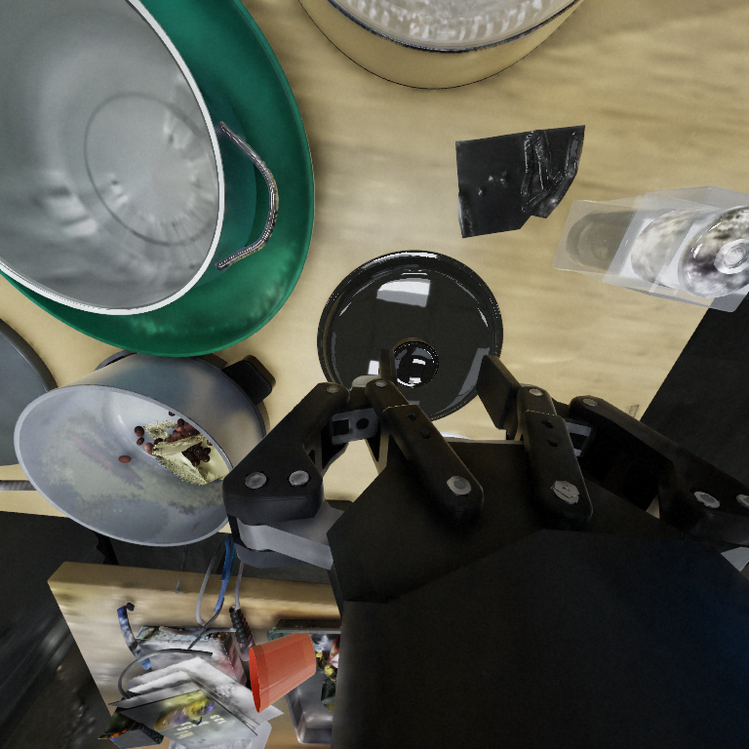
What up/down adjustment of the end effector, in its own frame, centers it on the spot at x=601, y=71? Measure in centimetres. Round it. It's 13 cm up in the gripper's frame.
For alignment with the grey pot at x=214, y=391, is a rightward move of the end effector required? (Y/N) N
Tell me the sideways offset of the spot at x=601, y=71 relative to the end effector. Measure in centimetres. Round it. Roughly 7 cm to the right.
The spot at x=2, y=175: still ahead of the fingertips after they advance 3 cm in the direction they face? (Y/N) N
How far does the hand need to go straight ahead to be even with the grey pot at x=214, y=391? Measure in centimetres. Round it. The grey pot at x=214, y=391: 1 cm.
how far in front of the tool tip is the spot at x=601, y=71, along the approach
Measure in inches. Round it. Roughly 2 in ahead of the tips.
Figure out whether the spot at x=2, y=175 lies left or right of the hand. Hmm, left.
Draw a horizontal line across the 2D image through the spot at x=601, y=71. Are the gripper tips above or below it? The gripper tips appear below the spot at x=601, y=71 in the 2D image.
